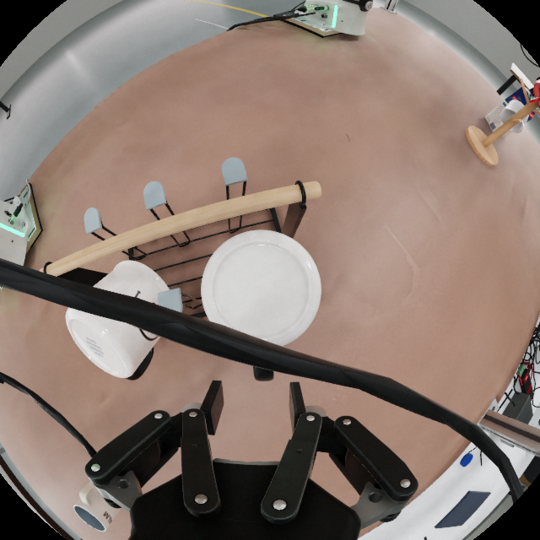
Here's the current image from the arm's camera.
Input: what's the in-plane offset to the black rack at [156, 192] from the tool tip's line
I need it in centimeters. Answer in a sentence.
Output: Getting the TCP in line with the black rack at [156, 192] takes 9 centimeters left and 15 centimeters up.
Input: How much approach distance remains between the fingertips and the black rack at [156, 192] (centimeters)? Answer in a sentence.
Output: In the pointing direction, the distance still to close between the jaws and the black rack at [156, 192] is 4 centimeters.
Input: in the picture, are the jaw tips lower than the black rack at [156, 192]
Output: Yes.
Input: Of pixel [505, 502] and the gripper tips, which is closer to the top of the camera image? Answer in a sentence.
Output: The gripper tips are closer to the top edge than pixel [505, 502].
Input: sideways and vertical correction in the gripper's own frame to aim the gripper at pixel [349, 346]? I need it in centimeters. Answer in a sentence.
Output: Aligning the claw with pixel [349, 346] in the gripper frame takes 12 centimeters right and 3 centimeters down.
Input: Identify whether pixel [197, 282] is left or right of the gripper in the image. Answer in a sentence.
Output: To reach pixel [197, 282], the hand has to go left.
